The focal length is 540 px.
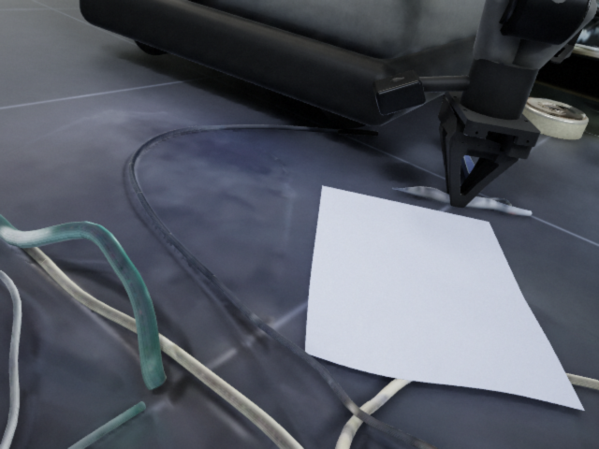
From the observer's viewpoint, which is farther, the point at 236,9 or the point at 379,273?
the point at 236,9

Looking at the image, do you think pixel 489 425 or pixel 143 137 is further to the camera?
pixel 143 137

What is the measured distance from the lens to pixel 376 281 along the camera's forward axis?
1.326 feet

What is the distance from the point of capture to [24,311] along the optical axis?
0.319 meters

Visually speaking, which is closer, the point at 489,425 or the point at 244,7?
the point at 489,425

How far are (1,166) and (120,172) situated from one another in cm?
9.7

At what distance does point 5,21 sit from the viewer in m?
0.852

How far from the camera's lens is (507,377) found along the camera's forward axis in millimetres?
327

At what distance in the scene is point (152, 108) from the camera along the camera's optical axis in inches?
25.10

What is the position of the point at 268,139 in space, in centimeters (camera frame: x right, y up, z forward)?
(-3.6, 9.7, 61.4)

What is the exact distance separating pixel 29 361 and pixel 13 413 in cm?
5.0

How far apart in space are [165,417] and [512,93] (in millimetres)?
380

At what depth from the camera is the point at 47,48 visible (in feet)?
2.520

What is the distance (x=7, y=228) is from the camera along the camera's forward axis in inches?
13.50

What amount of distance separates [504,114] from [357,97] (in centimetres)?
15.6

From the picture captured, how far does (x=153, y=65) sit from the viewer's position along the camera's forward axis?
78.6 cm

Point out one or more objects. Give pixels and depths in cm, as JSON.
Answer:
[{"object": "white paper sheet", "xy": [450, 296], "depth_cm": 40.2}, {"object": "thin black cable", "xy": [199, 267], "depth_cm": 37.5}, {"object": "mottled grey pen", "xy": [495, 205], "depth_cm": 54.6}]

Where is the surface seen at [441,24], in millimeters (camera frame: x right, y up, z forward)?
(161, 228, 612)
